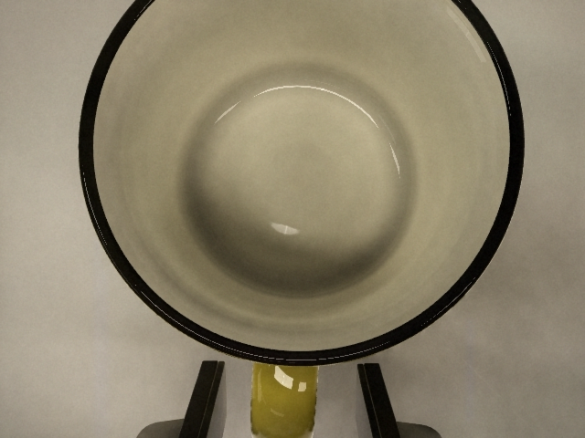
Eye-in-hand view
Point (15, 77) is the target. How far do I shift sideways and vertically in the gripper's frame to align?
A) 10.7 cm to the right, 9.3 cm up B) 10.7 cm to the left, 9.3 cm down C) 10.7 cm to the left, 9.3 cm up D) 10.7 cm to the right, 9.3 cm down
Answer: C)
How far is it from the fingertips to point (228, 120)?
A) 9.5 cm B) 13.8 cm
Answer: A)
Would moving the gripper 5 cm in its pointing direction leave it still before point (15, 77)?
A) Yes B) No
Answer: A)
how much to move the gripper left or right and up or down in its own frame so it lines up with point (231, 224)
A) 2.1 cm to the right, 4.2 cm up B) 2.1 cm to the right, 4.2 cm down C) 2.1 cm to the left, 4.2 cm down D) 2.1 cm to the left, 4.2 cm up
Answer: D)
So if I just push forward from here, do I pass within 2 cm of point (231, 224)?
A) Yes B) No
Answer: B)
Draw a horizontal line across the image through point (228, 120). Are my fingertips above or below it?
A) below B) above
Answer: A)
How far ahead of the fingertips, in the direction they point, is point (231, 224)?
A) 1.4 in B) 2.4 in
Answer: A)
